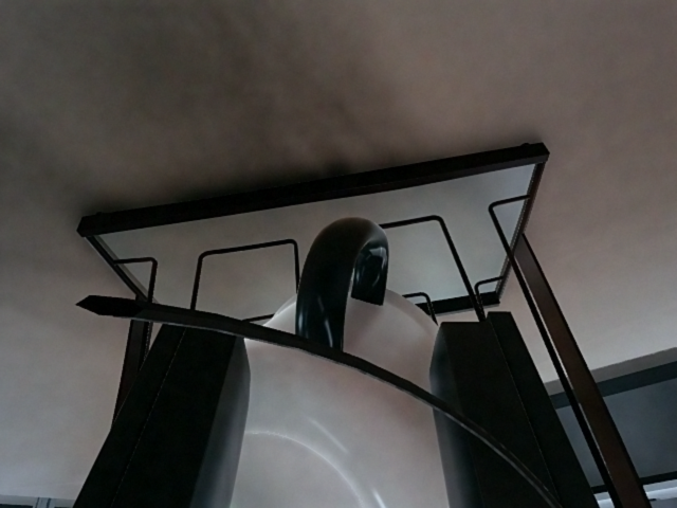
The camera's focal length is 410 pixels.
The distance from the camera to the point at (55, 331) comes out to 278 millimetres.
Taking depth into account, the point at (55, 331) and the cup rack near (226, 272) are 137 millimetres apart.
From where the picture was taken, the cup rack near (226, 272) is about 245 millimetres away.
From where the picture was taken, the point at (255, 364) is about 107 millimetres away.
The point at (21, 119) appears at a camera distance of 159 millimetres.
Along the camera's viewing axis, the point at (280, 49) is 149 millimetres out.
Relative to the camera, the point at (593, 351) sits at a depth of 414 millimetres.
